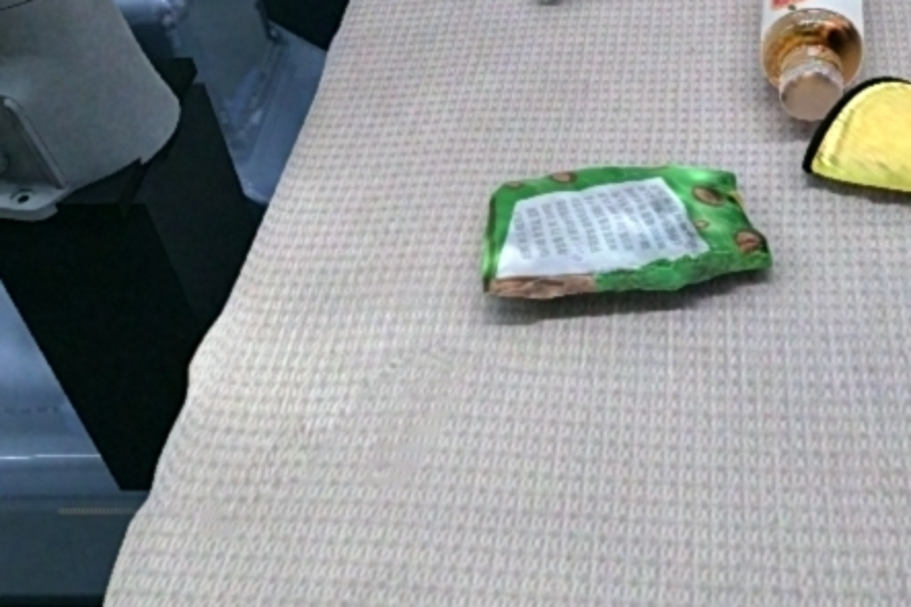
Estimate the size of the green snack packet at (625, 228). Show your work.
Physical span ≈ 15.9 cm
Opposite edges: (483, 238), (750, 220)
Apparent span = √((750 - 483)² + (238 - 220)²) = 268 px
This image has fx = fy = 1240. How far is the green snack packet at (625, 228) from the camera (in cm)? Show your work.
Distance = focal length × physical span / apparent span = 1240 × 15.9 / 268 = 73.6 cm
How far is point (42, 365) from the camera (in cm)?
125.0
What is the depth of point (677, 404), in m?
0.659
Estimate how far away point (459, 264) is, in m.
0.762
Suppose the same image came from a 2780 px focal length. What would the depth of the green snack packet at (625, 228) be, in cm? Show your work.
Distance = focal length × physical span / apparent span = 2780 × 15.9 / 268 = 164.9 cm
